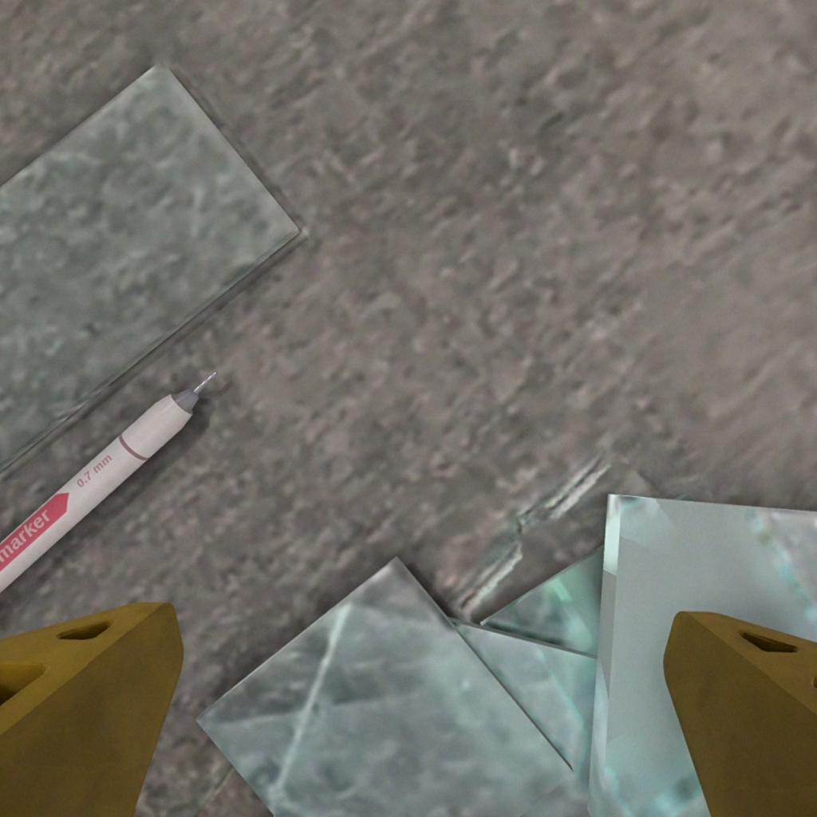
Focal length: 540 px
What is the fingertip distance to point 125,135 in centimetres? 15.9
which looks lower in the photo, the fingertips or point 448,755 point 448,755
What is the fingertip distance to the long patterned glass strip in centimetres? 13.2
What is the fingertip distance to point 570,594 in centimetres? 7.2
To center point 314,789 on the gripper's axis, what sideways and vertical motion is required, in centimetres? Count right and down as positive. (-2.7, 7.9)
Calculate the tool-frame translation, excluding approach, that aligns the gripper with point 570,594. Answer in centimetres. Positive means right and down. (4.1, 3.6)
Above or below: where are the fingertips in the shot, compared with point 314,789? above
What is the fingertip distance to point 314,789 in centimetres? 8.7
